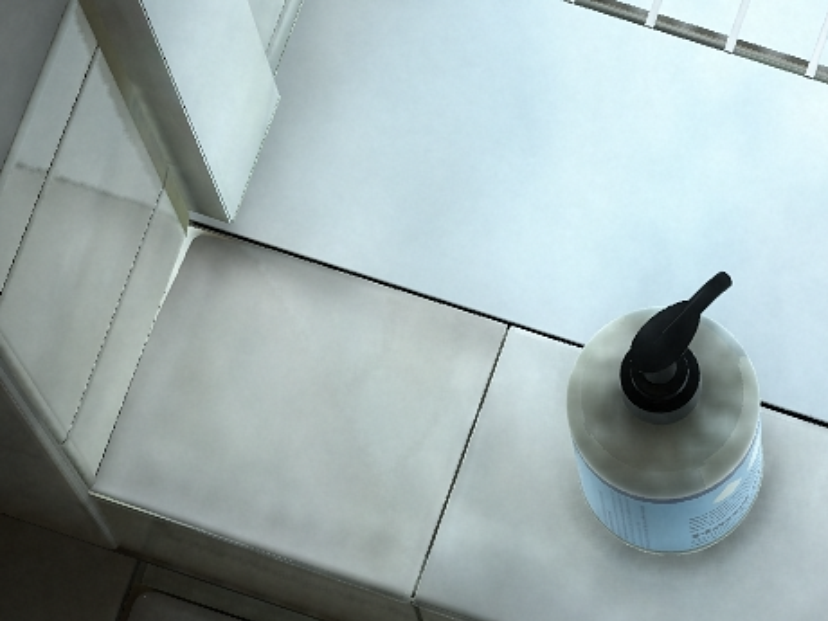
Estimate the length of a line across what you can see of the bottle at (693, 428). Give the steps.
True size ≈ 6.5 cm
Endpoints: (571, 435), (761, 425)
Apparent size = √((761 - 571)² + (435 - 425)²) = 190 px
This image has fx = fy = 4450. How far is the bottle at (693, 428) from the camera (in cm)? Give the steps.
Depth = focal length · true size / apparent size = 4450 · 6.5 / 190 = 152.2 cm
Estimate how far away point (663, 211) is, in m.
1.65
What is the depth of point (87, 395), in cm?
158.2
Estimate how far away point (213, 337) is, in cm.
165.0
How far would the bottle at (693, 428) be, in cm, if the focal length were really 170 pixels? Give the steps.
Depth = focal length · true size / apparent size = 170 · 6.5 / 190 = 5.8 cm
